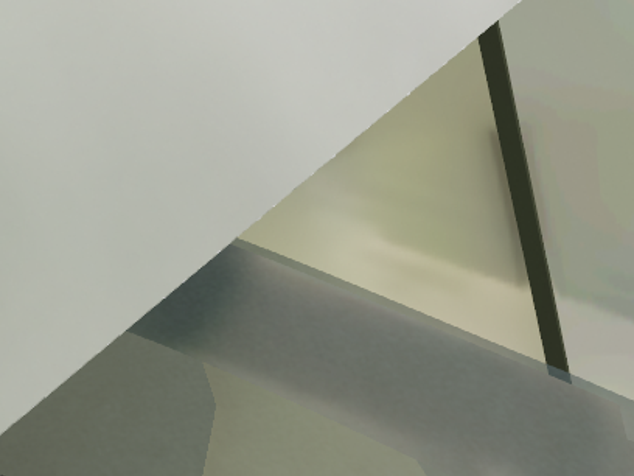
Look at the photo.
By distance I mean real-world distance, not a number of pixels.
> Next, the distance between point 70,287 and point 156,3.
approximately 10.7 cm
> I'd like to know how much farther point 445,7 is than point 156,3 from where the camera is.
approximately 20.3 cm
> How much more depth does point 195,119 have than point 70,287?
approximately 5.7 cm
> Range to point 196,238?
approximately 37.9 cm
